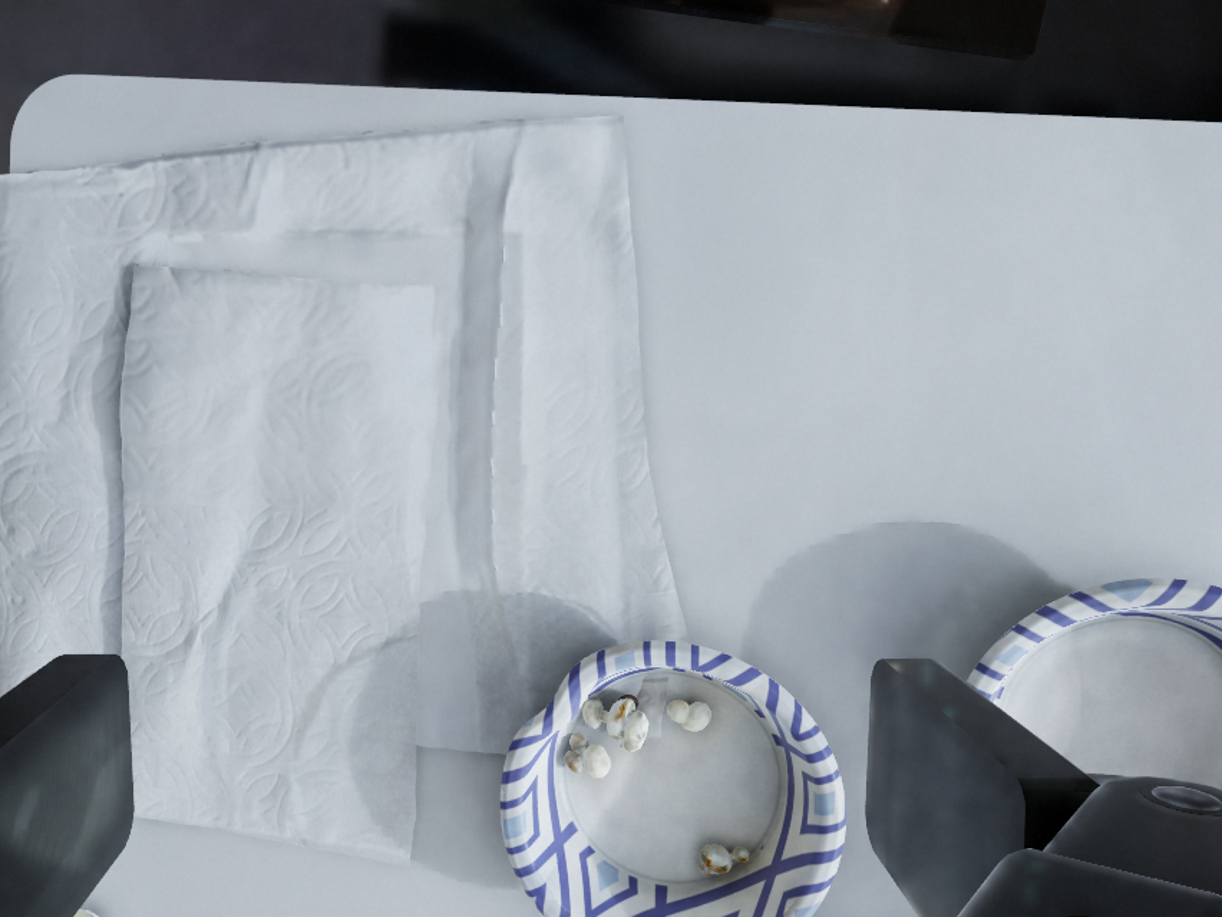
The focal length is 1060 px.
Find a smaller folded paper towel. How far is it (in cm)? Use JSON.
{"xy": [251, 609], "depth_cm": 52.4}
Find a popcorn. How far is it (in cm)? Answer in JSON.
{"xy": [623, 711], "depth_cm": 48.1}
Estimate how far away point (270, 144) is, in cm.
50.0
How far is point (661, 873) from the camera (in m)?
0.502
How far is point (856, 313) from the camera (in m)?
0.461
